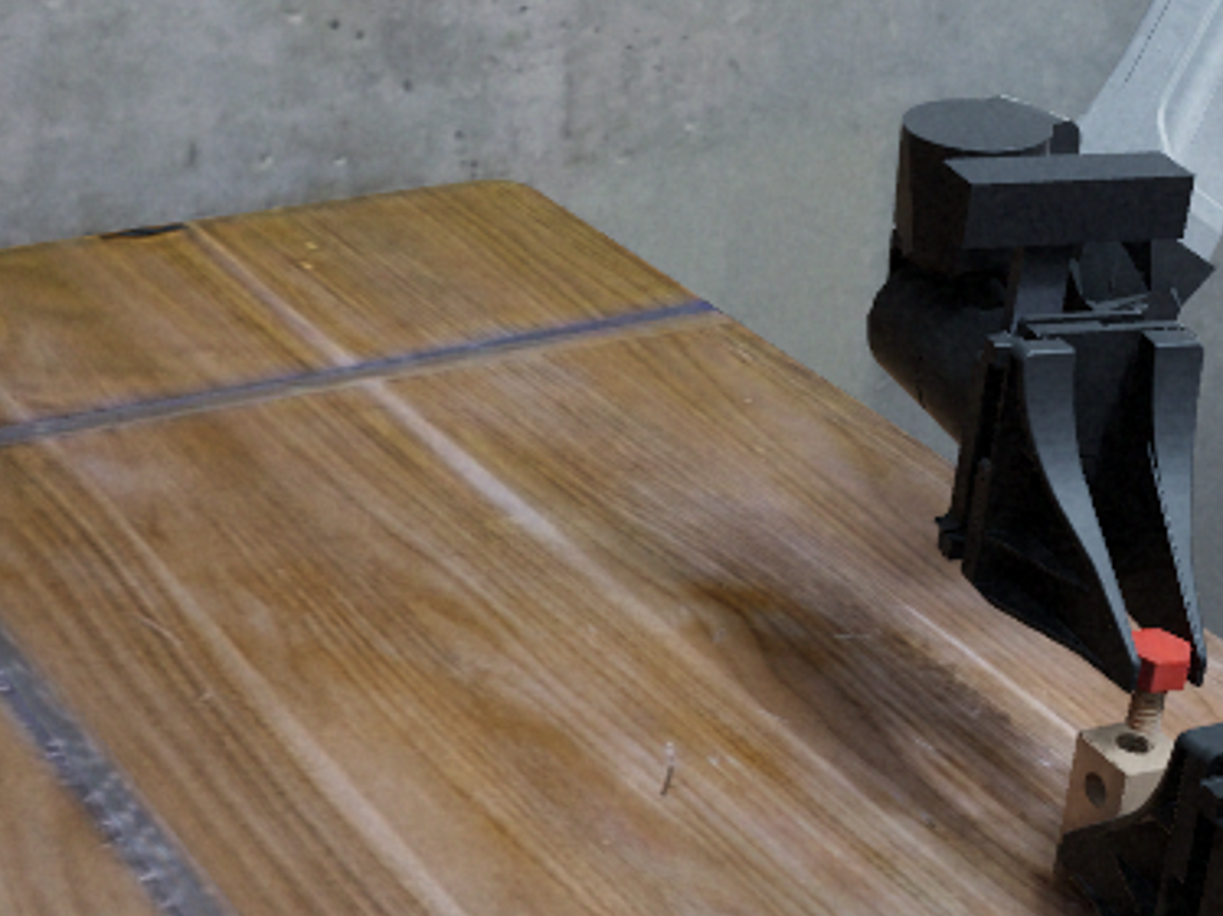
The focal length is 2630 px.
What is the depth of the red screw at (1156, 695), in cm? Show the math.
Actual size ≈ 3.6 cm
Edge pixels: (1154, 732), (1162, 631)
Size in the image = √((1162 - 1154)² + (732 - 631)²) = 101 px
Distance = focal length × actual size / size in the image = 2630 × 3.6 / 101 = 93.7 cm
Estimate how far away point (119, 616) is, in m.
1.101
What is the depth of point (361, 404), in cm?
130.5
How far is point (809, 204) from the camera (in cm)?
173.0
